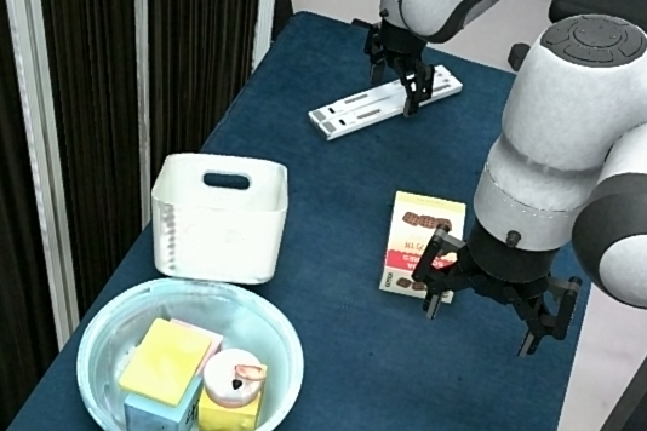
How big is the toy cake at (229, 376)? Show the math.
Actual span ~ 6.8 cm
Opposite edges: (204, 366), (259, 390)
Span in the image = sqrt((259 - 204)**2 + (390 - 366)**2) = 60 px
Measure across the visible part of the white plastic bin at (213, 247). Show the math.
Actual span ~ 15.5 cm
Opposite edges: (152, 212), (283, 224)
Span in the image = sqrt((283 - 152)**2 + (224 - 212)**2) = 132 px
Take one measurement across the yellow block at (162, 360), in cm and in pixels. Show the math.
Actual span ~ 7.6 cm
Opposite edges: (138, 348), (193, 377)
Span in the image = sqrt((193 - 138)**2 + (377 - 348)**2) = 62 px
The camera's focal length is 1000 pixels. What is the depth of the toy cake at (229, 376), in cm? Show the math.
Distance from the camera = focal length * actual span / span in the image = 1000 * 6.8 / 60 = 113.3 cm
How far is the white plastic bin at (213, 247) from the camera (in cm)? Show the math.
Distance from the camera = focal length * actual span / span in the image = 1000 * 15.5 / 132 = 117.4 cm
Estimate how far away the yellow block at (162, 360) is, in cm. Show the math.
Distance from the camera = focal length * actual span / span in the image = 1000 * 7.6 / 62 = 122.6 cm
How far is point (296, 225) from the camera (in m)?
1.431
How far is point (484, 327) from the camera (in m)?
1.346
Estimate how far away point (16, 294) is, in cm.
132.3
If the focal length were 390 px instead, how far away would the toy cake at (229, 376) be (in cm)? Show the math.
Distance from the camera = focal length * actual span / span in the image = 390 * 6.8 / 60 = 44.2 cm
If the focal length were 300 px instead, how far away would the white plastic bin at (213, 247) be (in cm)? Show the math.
Distance from the camera = focal length * actual span / span in the image = 300 * 15.5 / 132 = 35.2 cm
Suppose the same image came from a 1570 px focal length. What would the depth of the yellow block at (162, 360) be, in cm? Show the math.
Distance from the camera = focal length * actual span / span in the image = 1570 * 7.6 / 62 = 192.5 cm
